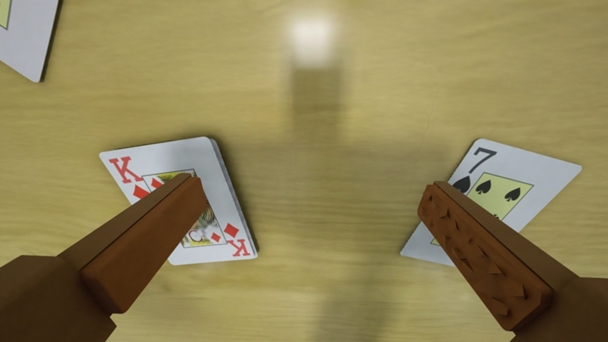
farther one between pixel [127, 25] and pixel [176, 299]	pixel [176, 299]
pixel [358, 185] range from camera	4 inches
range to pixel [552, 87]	3 inches
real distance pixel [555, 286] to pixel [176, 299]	9 inches
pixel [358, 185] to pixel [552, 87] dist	4 inches
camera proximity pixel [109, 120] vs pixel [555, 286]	pixel [555, 286]
